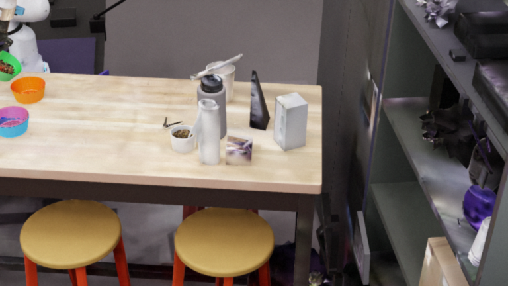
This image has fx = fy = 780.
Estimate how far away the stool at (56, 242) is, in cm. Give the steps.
Physical size ≈ 35.0 cm
Opposite edges: (19, 242), (122, 242)
Apparent size = 122 - 19 = 103 px
Distance = focal length * physical size / apparent size = 780 * 35.0 / 103 = 265.0 cm
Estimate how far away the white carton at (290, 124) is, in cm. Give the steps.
Physical size ≈ 18.0 cm
Opposite edges: (289, 150), (292, 93)
Apparent size = sqrt((292 - 289)^2 + (150 - 93)^2) = 57 px
Distance = focal length * physical size / apparent size = 780 * 18.0 / 57 = 246.3 cm
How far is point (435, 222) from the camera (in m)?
2.51
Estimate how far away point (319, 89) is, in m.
2.79
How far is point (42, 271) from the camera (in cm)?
300.8
